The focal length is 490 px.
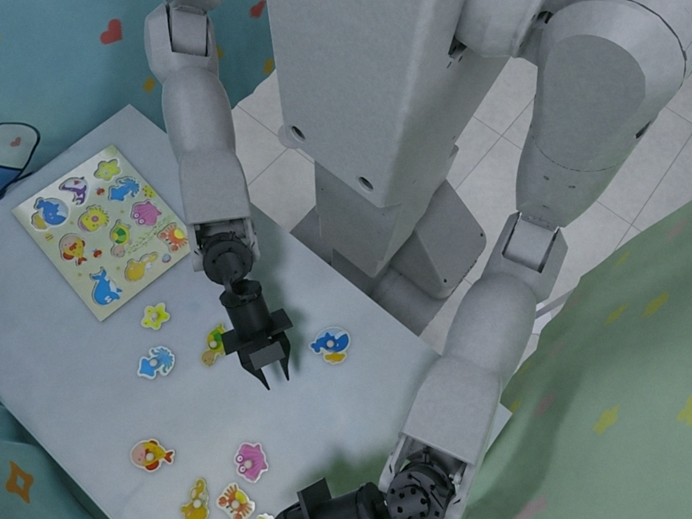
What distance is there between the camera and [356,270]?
1.219 metres

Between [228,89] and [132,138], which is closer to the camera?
[132,138]

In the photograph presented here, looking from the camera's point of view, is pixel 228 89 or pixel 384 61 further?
pixel 228 89

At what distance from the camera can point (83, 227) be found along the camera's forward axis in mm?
953

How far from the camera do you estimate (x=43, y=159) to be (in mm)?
1022

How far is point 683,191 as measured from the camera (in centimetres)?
189.8

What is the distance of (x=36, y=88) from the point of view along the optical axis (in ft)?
2.914

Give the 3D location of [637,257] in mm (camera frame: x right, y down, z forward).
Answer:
(563, -5, 932)

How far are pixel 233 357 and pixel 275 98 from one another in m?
1.368

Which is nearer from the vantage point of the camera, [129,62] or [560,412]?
[560,412]

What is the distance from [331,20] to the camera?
1.456 ft

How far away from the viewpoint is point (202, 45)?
2.707 ft

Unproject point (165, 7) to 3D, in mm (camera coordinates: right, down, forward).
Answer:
(-297, -414, 807)

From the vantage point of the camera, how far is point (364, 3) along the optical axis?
40.0 cm

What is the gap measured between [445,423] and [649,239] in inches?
26.07

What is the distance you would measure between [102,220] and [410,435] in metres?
0.732

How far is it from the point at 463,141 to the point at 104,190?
1.388 metres
